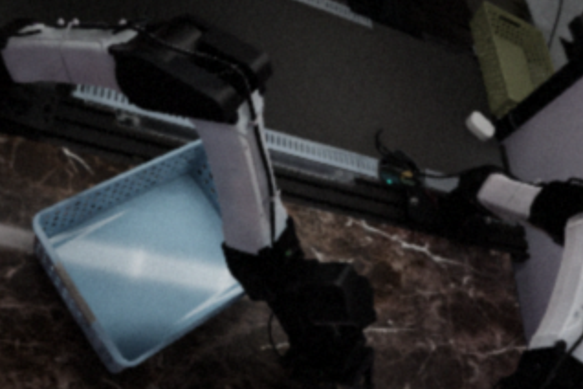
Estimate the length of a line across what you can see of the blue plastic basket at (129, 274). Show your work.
Real size ≈ 22.2 cm
Edge pixels: (110, 179), (181, 336)
Size in the image = sqrt((181 - 110)^2 + (336 - 179)^2) = 172 px
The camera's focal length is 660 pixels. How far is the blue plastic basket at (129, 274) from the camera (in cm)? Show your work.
Depth = focal length * real size / size in the image = 660 * 22.2 / 172 = 85.2 cm
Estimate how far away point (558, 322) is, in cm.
66.4
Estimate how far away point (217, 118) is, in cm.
59.3
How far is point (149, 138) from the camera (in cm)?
96.8
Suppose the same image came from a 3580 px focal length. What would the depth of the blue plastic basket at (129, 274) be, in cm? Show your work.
Depth = focal length * real size / size in the image = 3580 * 22.2 / 172 = 462.1 cm
